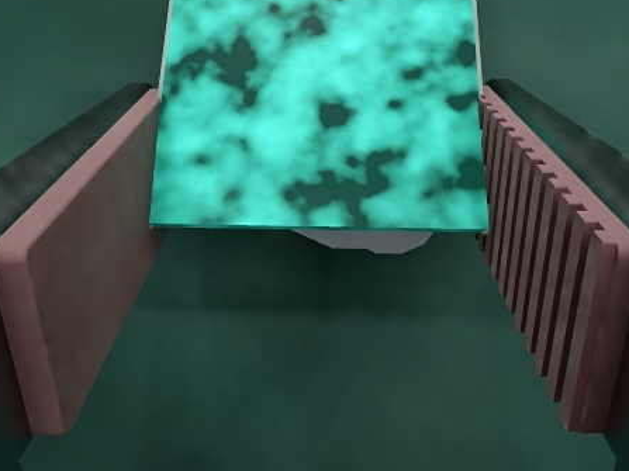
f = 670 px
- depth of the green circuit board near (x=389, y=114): 9.5cm
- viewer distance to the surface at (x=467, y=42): 10.0cm
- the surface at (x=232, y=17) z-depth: 10.2cm
